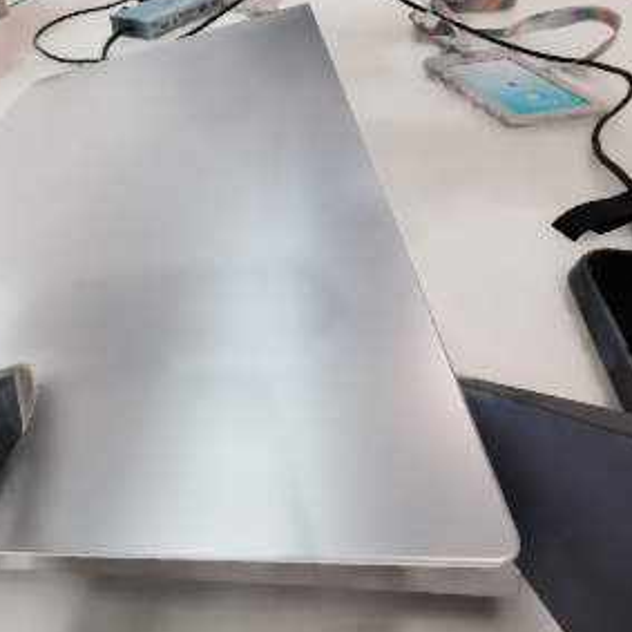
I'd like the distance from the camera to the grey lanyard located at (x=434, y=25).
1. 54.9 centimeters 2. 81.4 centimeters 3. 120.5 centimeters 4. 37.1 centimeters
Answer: 4
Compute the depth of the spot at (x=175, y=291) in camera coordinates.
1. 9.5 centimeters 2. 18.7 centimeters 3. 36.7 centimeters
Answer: 1
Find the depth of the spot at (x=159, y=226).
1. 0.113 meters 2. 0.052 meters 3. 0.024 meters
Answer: 1
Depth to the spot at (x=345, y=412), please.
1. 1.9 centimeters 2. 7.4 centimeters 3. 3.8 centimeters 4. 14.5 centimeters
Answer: 2
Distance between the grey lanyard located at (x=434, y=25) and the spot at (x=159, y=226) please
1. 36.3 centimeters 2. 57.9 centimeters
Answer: 1
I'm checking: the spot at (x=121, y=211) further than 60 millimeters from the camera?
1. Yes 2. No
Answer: 1
